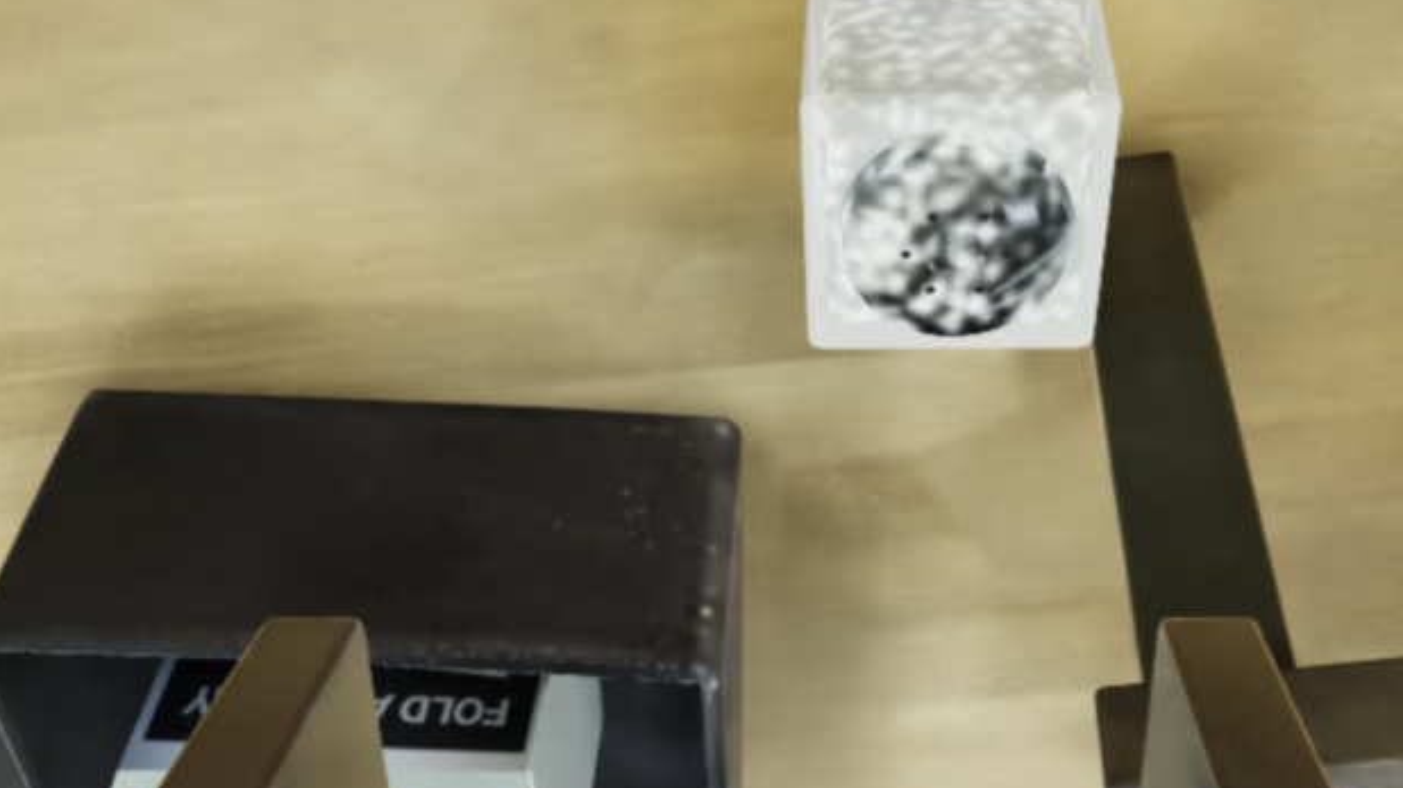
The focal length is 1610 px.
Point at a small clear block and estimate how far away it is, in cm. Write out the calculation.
Position in the image: (909, 5)
Opposite edges: (801, 90), (1118, 90)
Span in the image = 1118 - 801 = 317 px
Physical span ≈ 3.7 cm
Distance from the camera = focal length * physical span / span in the image = 1610 * 3.7 / 317 = 18.8 cm
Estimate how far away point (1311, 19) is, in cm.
26.4
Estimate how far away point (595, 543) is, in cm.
29.8
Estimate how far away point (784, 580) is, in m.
0.360
